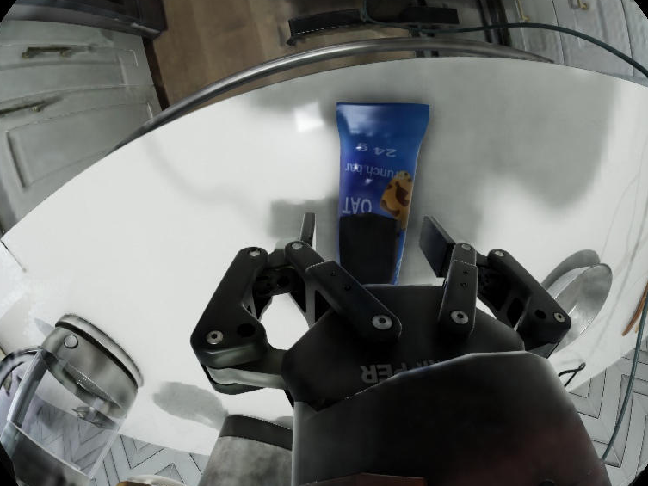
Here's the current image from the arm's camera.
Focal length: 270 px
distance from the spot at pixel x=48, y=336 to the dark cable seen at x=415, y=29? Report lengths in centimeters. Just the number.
94.0

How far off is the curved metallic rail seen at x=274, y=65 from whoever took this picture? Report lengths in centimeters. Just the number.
20.2

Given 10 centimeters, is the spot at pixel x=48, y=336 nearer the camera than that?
No.

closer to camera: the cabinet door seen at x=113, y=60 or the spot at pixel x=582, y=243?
spot at pixel x=582, y=243

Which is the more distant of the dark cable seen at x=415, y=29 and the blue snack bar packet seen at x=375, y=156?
dark cable

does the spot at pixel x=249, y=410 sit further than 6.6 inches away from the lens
Yes.

